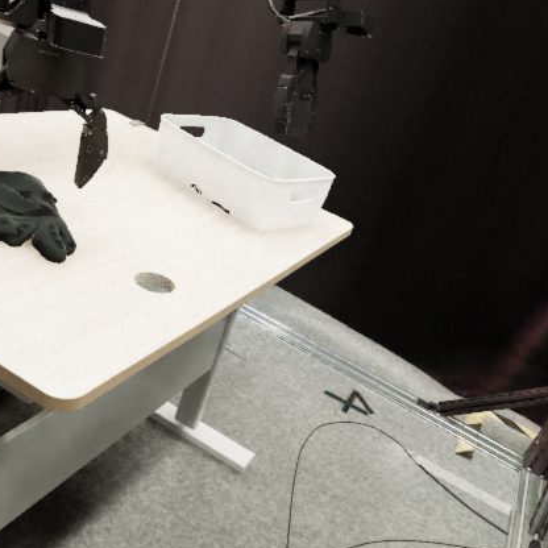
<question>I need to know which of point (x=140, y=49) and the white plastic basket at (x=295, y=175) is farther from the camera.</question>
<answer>Point (x=140, y=49)</answer>
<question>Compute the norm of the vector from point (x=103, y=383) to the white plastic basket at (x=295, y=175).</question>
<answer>Roughly 69 centimetres</answer>
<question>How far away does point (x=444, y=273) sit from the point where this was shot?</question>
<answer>Roughly 210 centimetres</answer>
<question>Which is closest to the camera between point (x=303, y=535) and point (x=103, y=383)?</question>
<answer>Point (x=103, y=383)</answer>
